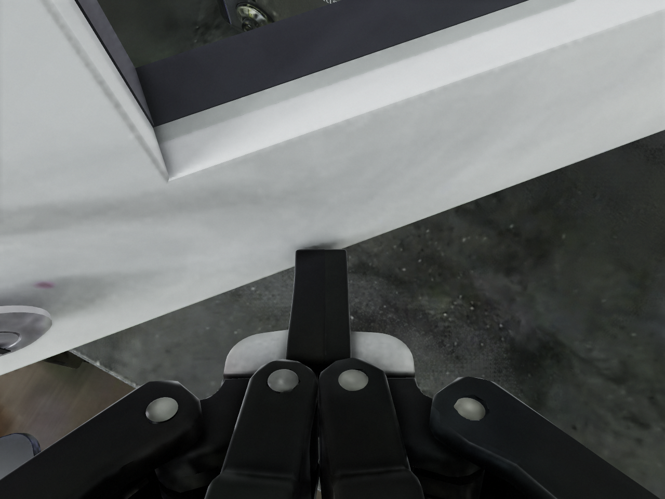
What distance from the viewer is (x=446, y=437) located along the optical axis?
0.318 feet

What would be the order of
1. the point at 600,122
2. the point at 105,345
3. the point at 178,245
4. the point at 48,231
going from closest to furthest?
the point at 48,231, the point at 178,245, the point at 600,122, the point at 105,345

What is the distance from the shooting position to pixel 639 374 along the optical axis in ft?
1.951

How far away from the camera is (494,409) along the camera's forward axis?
0.323 feet

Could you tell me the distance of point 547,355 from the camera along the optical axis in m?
0.601

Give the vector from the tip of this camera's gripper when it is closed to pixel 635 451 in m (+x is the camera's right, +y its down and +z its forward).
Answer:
(0.281, 0.178, 0.426)

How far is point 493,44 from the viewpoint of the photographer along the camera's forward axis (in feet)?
0.309

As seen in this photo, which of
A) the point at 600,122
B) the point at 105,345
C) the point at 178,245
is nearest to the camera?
the point at 178,245

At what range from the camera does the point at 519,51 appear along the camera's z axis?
0.094m

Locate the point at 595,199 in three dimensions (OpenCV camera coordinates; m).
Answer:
(0.272, -0.052, 0.646)

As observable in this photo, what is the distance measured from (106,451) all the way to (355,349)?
4.7 cm

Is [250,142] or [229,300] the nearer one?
[250,142]

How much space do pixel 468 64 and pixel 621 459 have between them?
582mm

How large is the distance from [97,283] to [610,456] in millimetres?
577

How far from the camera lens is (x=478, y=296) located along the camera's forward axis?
0.619m

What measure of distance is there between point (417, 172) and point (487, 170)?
23 mm

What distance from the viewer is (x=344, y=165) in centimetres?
10.7

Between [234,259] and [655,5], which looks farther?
[234,259]

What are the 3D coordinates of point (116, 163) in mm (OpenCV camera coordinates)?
(-27, -11, 79)

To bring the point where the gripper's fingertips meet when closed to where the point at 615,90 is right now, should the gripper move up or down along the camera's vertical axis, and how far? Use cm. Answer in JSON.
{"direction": "up", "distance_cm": 3.9}

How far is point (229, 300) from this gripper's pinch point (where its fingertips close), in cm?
48.5

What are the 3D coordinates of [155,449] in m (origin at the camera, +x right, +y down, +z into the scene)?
(-0.026, 0.030, 0.093)

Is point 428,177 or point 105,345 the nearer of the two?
point 428,177

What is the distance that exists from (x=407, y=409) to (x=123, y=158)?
2.42 inches

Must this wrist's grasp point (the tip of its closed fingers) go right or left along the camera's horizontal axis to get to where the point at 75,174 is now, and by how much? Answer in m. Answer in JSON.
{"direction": "left", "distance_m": 0.030}

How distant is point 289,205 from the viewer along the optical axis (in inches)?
4.50

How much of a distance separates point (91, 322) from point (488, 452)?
3.42 inches
